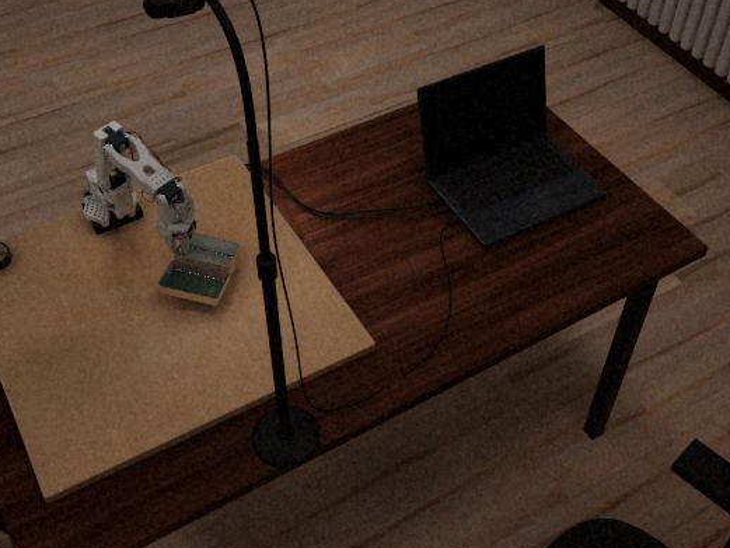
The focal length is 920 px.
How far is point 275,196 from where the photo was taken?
6.465 ft

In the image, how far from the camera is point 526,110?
2021 millimetres

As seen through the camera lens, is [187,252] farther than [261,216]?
Yes

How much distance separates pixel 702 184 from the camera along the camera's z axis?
3090 millimetres

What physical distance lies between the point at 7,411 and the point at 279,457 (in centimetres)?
48.7

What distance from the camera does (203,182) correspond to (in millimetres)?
1969

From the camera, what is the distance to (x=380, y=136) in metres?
2.101

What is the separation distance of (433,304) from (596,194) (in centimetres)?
46.3

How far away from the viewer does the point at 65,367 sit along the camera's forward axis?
165.5cm

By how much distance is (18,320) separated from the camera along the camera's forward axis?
1725mm

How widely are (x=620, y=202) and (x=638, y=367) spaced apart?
79.0cm

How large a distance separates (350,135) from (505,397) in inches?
34.80

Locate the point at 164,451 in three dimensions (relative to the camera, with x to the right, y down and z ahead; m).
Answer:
(-0.336, 0.298, 1.567)

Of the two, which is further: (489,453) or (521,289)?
(489,453)

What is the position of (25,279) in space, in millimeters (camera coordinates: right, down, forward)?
(-651, 10, 1790)

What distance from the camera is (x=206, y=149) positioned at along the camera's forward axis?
125.87 inches

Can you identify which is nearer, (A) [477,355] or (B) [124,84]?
(A) [477,355]
